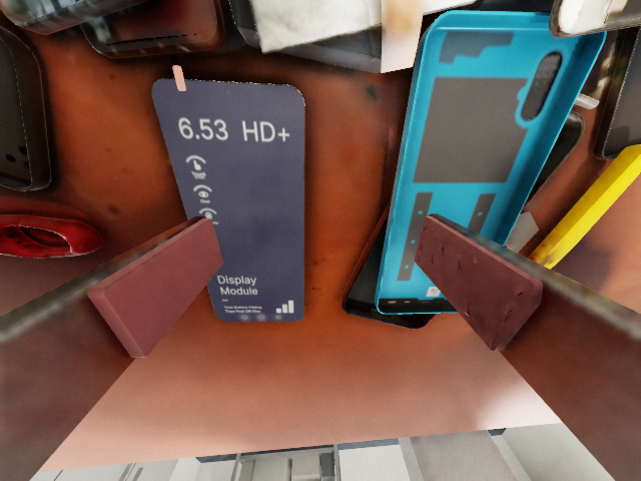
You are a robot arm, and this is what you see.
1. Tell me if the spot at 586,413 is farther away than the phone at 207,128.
No.
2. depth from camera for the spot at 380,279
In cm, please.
13.4 cm.
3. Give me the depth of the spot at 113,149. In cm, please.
10.8 cm.
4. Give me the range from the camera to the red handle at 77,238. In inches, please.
4.5 in.
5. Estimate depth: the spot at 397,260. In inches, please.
5.2 in.
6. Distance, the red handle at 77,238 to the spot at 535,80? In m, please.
0.264 m.
